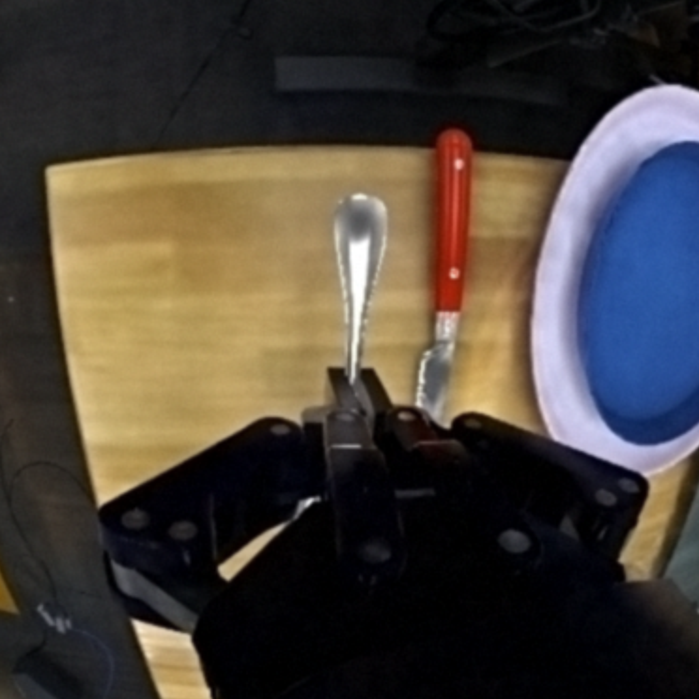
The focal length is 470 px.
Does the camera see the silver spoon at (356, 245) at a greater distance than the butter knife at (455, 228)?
no

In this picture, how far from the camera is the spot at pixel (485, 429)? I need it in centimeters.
12.5 centimeters

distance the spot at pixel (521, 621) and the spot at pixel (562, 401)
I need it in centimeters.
24.7 centimeters

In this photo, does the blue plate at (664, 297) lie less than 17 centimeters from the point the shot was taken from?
no

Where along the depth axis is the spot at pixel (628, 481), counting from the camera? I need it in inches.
3.9 inches

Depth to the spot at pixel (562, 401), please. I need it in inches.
10.2 inches

